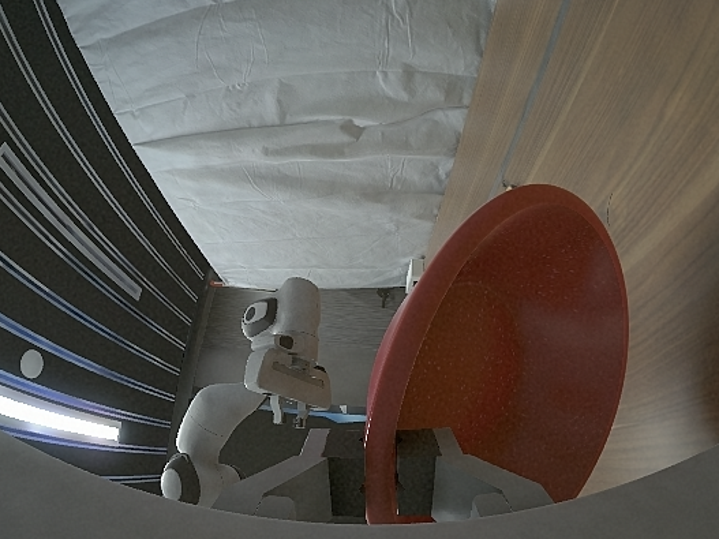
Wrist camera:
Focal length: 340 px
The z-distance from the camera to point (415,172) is 875 mm.
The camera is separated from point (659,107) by 145 mm.
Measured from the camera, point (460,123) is 703 mm away.
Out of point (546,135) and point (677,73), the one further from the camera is point (546,135).
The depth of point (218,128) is 737 mm.
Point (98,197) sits 1353 mm from the camera.
